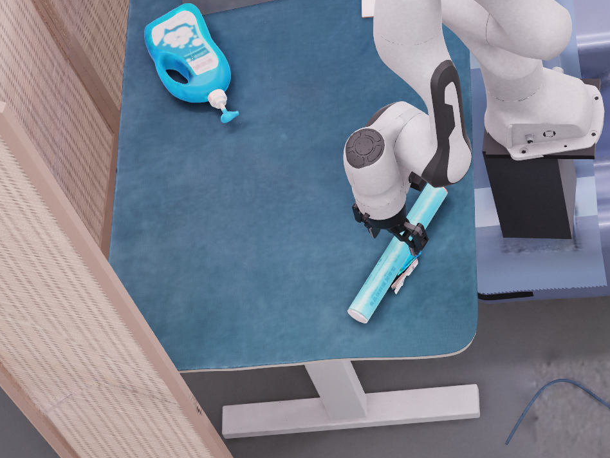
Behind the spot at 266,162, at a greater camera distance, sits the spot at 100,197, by 0.80 meters.
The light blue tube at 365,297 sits 3.32 meters from the camera.
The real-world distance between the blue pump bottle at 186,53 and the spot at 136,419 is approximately 0.73 meters.
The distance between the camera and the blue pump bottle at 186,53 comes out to 3.66 meters.
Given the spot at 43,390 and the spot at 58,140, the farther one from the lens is the spot at 58,140.
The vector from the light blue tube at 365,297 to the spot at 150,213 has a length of 0.50 meters.
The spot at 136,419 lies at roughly 3.55 meters from the camera.
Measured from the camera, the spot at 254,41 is 3.71 meters away.
